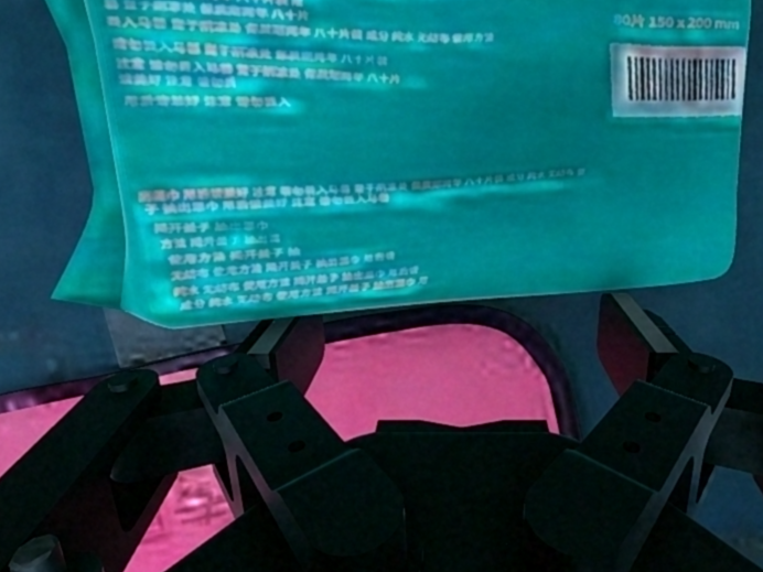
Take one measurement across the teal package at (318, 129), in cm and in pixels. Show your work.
Real size ~ 18.3 cm
Opposite edges: (79, 114), (738, 158)
Size in pixels = sqrt((738 - 79)**2 + (158 - 114)**2) = 660 px
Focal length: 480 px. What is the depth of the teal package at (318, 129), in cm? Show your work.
Depth = focal length * real size / size in pixels = 480 * 18.3 / 660 = 13.3 cm
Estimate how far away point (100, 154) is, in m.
0.13
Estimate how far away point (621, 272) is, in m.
0.14
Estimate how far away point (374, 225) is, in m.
0.12
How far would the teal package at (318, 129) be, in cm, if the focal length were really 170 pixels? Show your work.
Depth = focal length * real size / size in pixels = 170 * 18.3 / 660 = 4.7 cm
